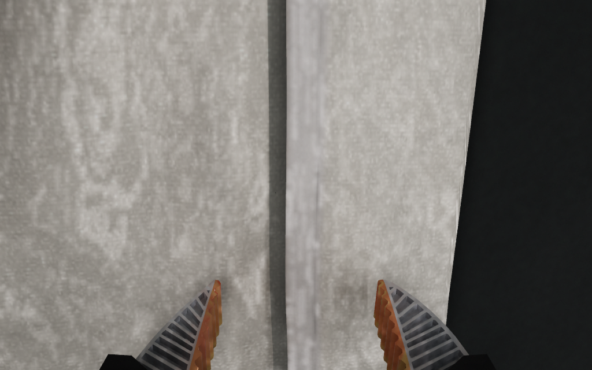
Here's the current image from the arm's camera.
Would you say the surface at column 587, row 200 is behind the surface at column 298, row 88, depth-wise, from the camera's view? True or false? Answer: True
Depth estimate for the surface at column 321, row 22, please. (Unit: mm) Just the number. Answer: 142
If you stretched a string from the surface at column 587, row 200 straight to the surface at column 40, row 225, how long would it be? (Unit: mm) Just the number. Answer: 193
